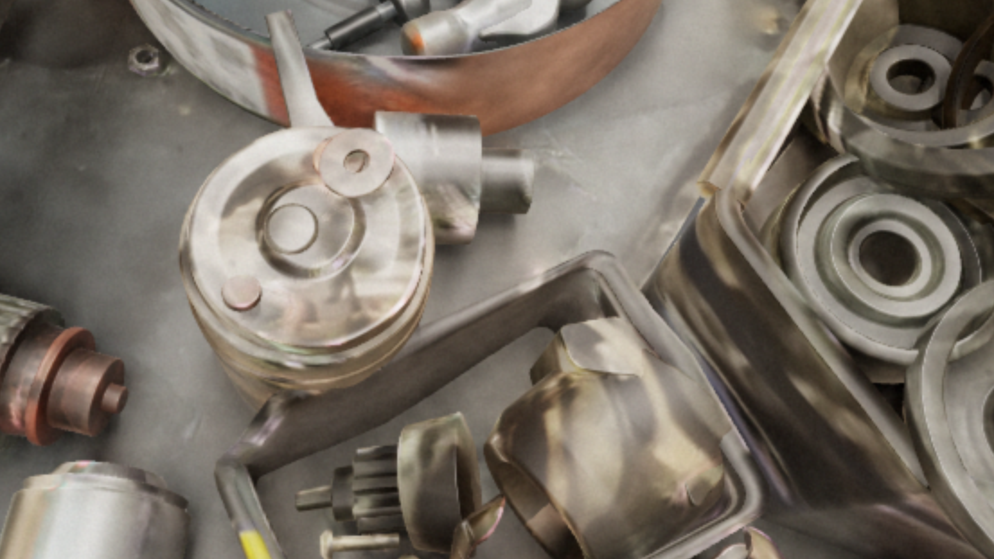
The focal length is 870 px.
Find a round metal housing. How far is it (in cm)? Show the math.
Pixel: (355, 281)
Opposite edges: (182, 280), (393, 148)
Apparent size = sqrt((393 - 182)^2 + (280 - 148)^2) = 249 px
Actual size ≈ 7.6 cm
Depth = focal length * actual size / apparent size = 870 * 7.6 / 249 = 26.6 cm
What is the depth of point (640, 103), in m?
0.43
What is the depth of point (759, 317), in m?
0.27
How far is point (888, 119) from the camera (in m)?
0.30
